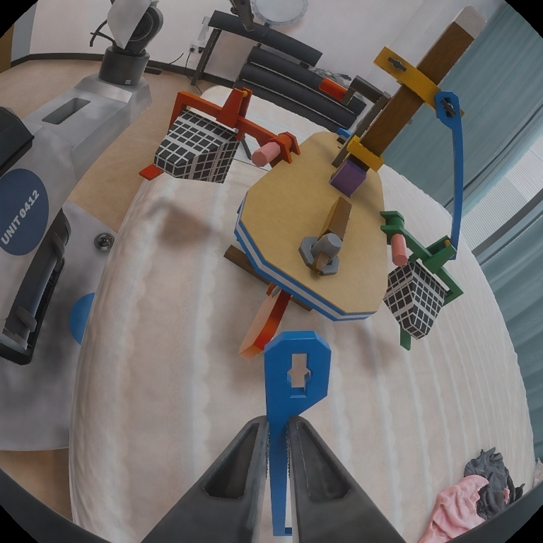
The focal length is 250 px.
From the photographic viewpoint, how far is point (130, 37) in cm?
21.3

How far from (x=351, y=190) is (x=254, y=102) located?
72.1 centimetres

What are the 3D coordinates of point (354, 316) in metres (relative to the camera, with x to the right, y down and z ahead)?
(0.049, 0.026, 0.137)

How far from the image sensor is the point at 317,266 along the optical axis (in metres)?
0.125

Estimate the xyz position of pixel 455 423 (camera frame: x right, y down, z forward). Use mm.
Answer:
(335, 277, 298)

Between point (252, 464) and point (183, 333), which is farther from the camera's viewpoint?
point (183, 333)

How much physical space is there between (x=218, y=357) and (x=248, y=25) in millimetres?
490

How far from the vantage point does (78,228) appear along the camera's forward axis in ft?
1.190

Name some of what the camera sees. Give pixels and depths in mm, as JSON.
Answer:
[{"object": "red blade", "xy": [266, 327], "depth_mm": 145}, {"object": "mast", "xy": [428, 65], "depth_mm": 118}, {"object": "long thin blue bar", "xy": [297, 399], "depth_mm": 76}, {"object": "yellow toy ship component", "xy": [407, 78], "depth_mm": 131}]

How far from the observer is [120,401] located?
0.157 m

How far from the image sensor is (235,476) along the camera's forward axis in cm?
4.5

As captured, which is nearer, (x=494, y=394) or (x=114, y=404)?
(x=114, y=404)

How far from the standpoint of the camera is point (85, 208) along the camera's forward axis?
646 millimetres

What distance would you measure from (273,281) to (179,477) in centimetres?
17.8

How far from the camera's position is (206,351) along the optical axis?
0.707 feet

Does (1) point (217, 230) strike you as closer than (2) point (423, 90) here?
No

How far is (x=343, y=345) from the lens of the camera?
0.960ft

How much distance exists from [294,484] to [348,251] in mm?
144
